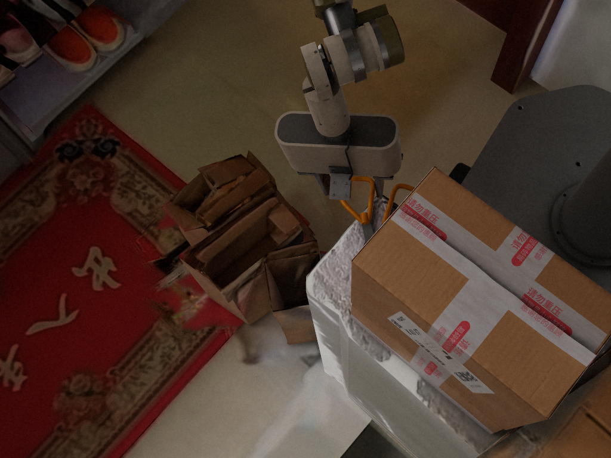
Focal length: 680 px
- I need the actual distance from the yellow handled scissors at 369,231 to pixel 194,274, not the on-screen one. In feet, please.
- 2.3 ft.
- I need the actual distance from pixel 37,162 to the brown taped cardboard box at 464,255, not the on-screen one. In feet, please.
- 5.3 ft.
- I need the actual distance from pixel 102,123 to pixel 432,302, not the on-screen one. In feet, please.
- 5.2 ft.
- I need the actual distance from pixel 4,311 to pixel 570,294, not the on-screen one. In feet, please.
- 5.3 ft.
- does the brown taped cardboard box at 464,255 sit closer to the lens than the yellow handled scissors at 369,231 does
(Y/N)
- Y.
